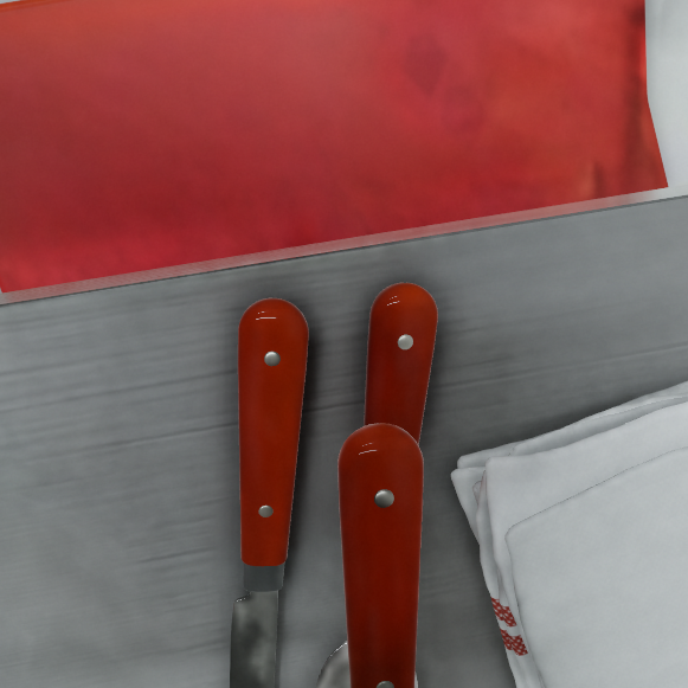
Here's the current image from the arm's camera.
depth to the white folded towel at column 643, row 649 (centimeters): 16.9
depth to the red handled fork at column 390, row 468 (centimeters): 11.4
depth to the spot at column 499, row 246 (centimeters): 16.1
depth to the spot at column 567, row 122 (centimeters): 32.2
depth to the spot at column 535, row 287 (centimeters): 16.5
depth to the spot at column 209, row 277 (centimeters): 15.5
